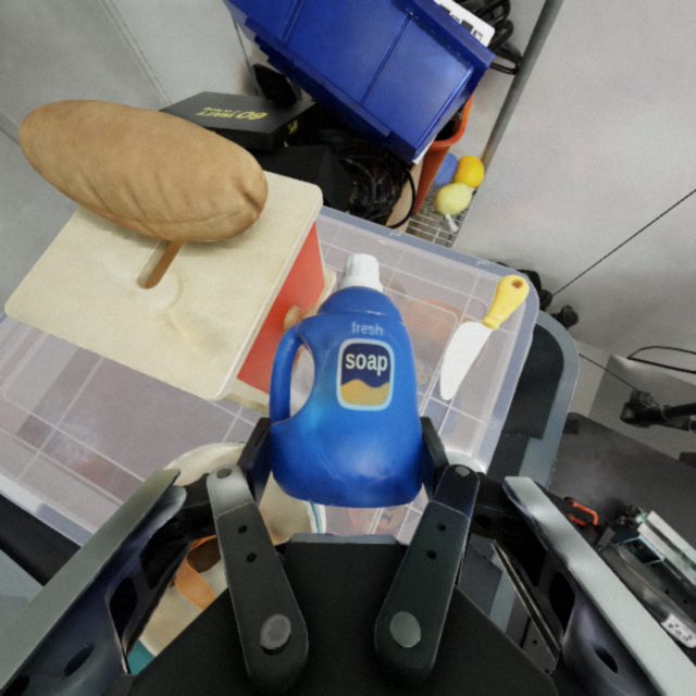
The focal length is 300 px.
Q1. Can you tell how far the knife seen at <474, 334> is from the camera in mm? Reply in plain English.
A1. The camera is 268 millimeters from the knife seen at <474, 334>.

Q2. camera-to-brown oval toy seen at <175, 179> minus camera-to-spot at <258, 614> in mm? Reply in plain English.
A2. Close to 72 millimeters.

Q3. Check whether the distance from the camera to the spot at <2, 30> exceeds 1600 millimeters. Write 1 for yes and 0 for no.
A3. 0

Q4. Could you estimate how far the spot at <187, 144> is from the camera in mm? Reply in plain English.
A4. Depth: 134 millimeters.

